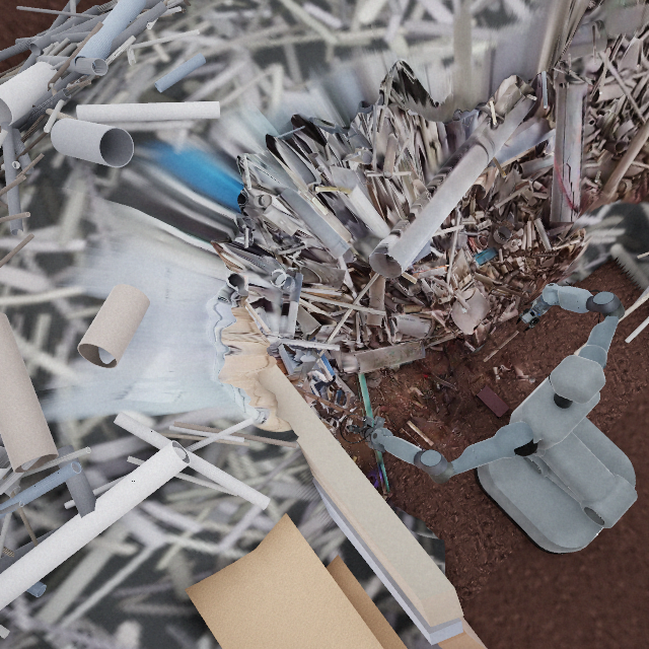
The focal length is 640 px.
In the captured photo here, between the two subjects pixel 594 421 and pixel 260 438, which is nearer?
pixel 260 438

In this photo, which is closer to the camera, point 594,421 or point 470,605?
point 470,605

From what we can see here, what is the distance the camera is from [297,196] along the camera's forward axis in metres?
2.992

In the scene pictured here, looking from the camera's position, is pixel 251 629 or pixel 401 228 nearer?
pixel 251 629

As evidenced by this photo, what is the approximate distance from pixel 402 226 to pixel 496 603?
1.816m

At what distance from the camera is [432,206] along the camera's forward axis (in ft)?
10.249

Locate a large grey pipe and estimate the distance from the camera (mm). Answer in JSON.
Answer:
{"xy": [409, 233], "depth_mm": 3054}

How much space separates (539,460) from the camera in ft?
9.358

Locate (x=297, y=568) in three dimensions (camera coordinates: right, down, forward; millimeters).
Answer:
(-110, 995, 2615)

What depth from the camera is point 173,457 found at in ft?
7.810

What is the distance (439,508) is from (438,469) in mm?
673

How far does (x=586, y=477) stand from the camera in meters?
2.728

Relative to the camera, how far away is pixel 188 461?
2.458 m

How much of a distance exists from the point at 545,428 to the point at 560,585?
3.319 feet

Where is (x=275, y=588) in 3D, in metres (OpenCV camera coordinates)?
(-0.198, 1.066, 2.586)

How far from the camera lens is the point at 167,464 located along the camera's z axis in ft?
7.813

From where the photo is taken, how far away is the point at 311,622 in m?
2.544

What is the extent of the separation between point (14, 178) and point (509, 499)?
267.6 cm
